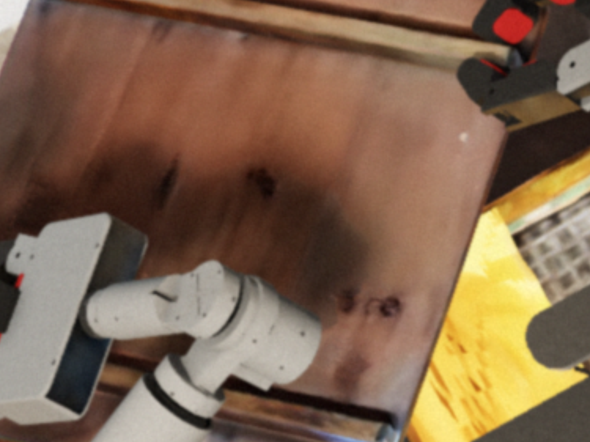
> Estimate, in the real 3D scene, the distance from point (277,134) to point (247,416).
1.0 ft
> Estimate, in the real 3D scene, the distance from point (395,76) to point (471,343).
1.4 ft
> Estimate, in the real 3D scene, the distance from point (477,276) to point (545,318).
3.4 ft
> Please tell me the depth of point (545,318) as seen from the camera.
6.8 ft
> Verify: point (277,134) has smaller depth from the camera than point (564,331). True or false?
False
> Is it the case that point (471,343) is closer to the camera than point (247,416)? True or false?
False
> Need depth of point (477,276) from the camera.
10.3 ft
